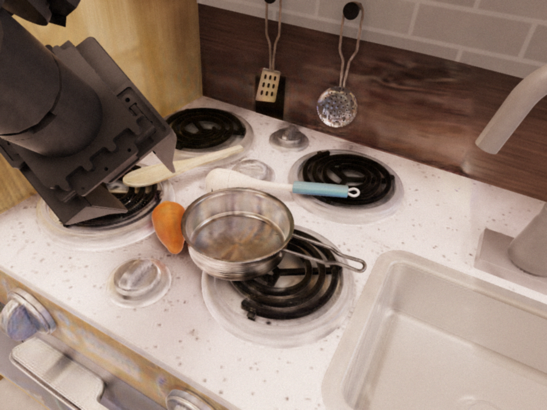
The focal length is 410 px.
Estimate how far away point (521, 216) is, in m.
0.46
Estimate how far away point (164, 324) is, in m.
0.32
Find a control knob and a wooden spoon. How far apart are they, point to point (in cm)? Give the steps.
Control knob: at (23, 323), depth ≈ 38.2 cm
Wooden spoon: at (130, 180), depth ≈ 42.6 cm
Gap across the image ≈ 16.1 cm
Depth gap = 42.6 − 38.2 = 4.4 cm
Total distance = √(gap across the image² + depth gap²) = √(16.1² + 4.4²) = 16.7 cm
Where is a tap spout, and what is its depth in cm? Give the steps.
Position in the image: (520, 105)
Opposite edges: (505, 99), (525, 116)
Apparent size = √((525 − 505)² + (116 − 99)²) = 26 px
Physical size ≈ 1.9 cm
Distance = focal length × physical size ÷ apparent size = 410 × 1.9 ÷ 26 = 30.0 cm
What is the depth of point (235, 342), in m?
0.32
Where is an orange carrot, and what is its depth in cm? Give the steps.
Position in the image: (169, 214)
Opposite edges: (167, 249), (168, 200)
Apparent size = √((168 − 167)² + (249 − 200)²) = 49 px
Physical size ≈ 4.8 cm
Distance = focal length × physical size ÷ apparent size = 410 × 4.8 ÷ 49 = 40.2 cm
